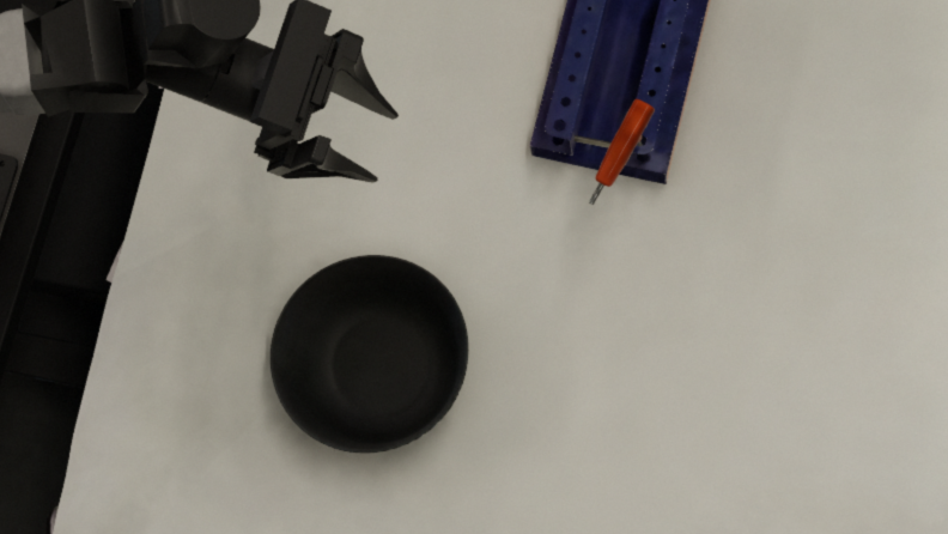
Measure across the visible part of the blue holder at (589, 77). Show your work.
Real size ~ 12.3 cm
Opposite edges: (557, 39), (693, 70)
Size in pixels = sqrt((693 - 557)**2 + (70 - 39)**2) = 139 px
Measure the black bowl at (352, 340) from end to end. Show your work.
Real size ~ 16.9 cm
Opposite edges: (270, 353), (468, 353)
Size in pixels = 468 - 270 = 198 px
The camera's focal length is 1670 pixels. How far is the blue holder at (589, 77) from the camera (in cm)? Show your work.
Depth = focal length * real size / size in pixels = 1670 * 12.3 / 139 = 147.8 cm
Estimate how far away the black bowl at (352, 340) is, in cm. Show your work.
Depth = focal length * real size / size in pixels = 1670 * 16.9 / 198 = 142.5 cm
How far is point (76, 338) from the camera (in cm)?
235.5
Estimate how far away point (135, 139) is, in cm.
229.5
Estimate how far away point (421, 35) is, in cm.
154.4
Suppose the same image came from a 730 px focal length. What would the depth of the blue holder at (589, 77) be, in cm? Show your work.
Depth = focal length * real size / size in pixels = 730 * 12.3 / 139 = 64.6 cm
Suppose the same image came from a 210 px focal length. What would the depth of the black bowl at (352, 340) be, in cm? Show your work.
Depth = focal length * real size / size in pixels = 210 * 16.9 / 198 = 17.9 cm
